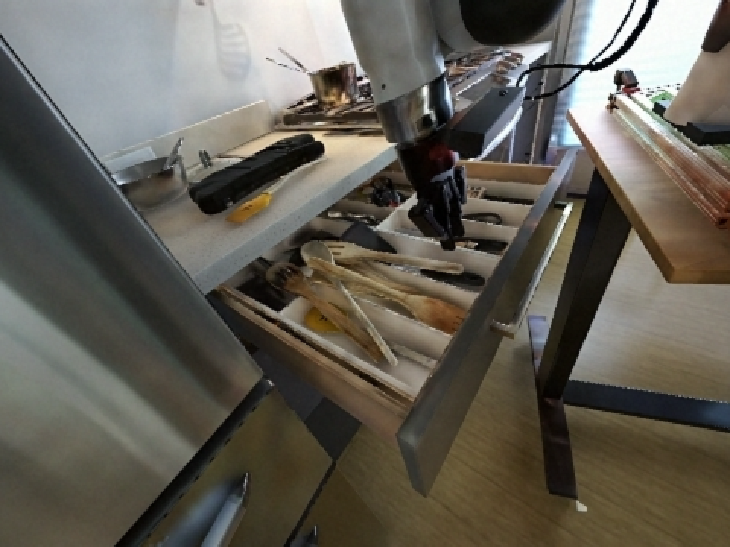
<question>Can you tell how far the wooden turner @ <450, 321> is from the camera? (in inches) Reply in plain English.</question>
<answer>Maybe 17.8 inches.</answer>
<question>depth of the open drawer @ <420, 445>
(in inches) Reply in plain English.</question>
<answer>It's about 9.9 inches away.</answer>
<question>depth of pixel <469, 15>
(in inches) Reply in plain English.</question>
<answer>It's 10.0 inches away.</answer>
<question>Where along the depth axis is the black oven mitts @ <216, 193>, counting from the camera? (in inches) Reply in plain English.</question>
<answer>22.6 inches from the camera.</answer>
